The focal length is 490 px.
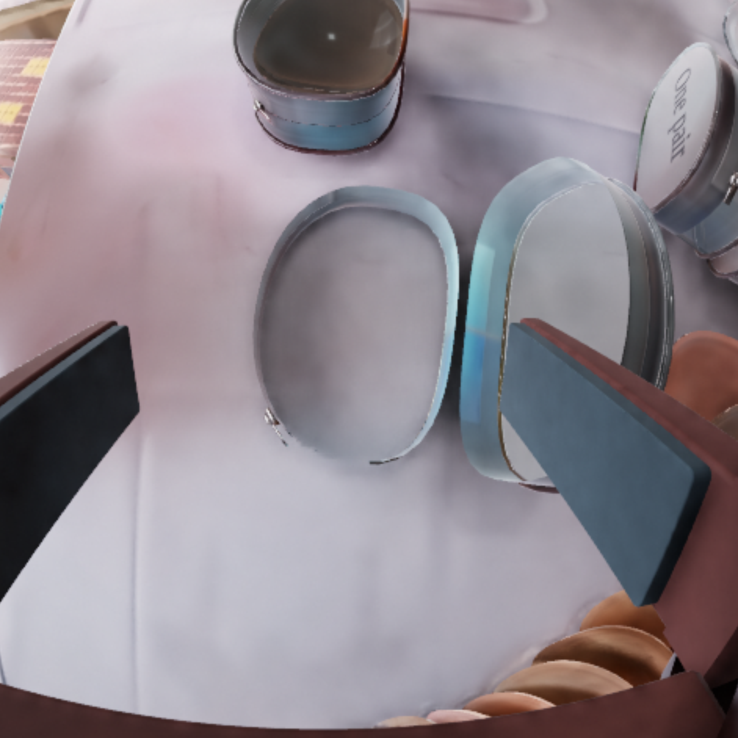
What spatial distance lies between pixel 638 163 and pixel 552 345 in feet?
1.132

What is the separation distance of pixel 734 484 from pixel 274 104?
300mm

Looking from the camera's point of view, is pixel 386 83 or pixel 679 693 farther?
pixel 386 83

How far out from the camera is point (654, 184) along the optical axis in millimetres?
289

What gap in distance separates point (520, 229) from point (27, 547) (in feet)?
0.933

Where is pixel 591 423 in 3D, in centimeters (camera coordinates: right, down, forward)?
(3.2, 0.7, 6.5)

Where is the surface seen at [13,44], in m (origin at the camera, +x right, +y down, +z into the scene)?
(-0.625, -0.610, 0.592)

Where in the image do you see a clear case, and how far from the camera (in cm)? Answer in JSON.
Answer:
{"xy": [721, 143], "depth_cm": 22.6}

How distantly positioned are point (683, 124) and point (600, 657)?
349 mm

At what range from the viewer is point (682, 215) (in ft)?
0.885

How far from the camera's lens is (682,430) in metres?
0.050

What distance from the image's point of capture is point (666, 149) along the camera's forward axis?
281 millimetres

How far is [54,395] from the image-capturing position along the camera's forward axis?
0.201ft

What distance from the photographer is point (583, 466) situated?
6.6 cm

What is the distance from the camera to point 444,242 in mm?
296

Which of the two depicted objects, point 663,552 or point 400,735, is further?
point 663,552

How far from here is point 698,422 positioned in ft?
0.169

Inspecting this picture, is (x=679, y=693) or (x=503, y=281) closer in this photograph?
(x=679, y=693)
